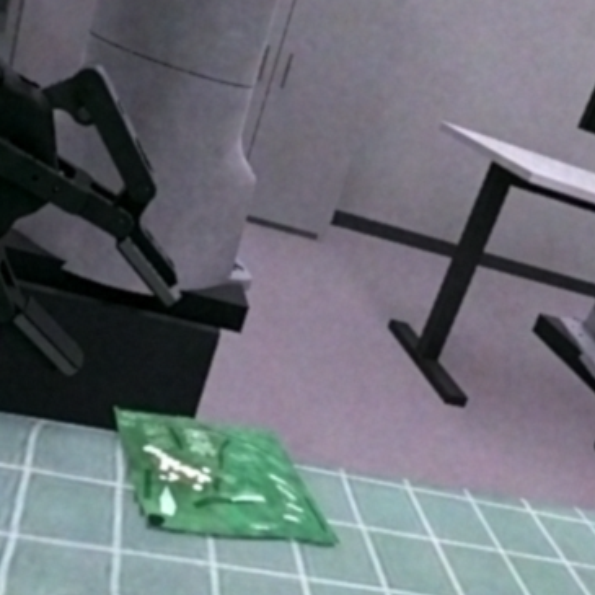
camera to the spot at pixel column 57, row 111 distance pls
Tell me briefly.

Its depth is about 58.1 centimeters.

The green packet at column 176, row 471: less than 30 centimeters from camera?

No

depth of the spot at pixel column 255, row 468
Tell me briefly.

Approximately 41.7 centimeters.

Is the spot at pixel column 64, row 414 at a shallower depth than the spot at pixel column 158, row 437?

No

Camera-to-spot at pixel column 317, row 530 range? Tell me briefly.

It's 39.1 centimeters away.

